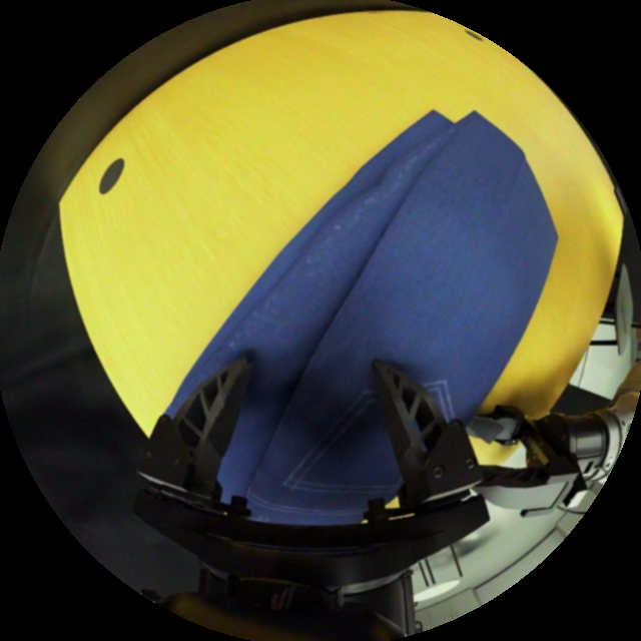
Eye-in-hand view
Q: For the surface at (x=402, y=81), what's the left/right correction for the gripper in cm? Round it.
A: To line the gripper up with the surface at (x=402, y=81), it needs to move 11 centimetres right.
Q: how far left-right is the surface at (x=407, y=101) relative to the hand
I need it in cm. Round it.
A: Laterally, the surface at (x=407, y=101) lies away from the gripper tips by 11 centimetres right.
Q: Suppose you drive the end effector forward by 7 centimetres. Would you still come up short of the surface at (x=407, y=101)?
A: yep
